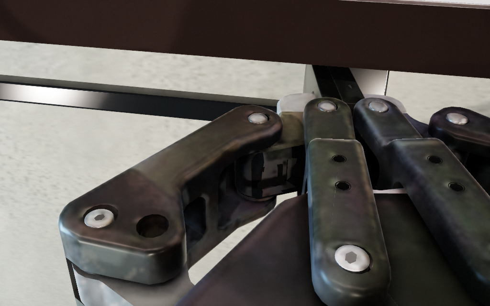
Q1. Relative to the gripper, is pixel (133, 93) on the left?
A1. yes

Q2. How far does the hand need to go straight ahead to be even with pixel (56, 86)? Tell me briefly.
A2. Approximately 0.053 metres.

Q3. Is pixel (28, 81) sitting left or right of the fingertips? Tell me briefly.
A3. Left.

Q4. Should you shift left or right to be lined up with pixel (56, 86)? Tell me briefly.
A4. Going by the photo, left.

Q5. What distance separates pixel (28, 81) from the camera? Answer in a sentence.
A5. Its depth is about 0.232 metres.

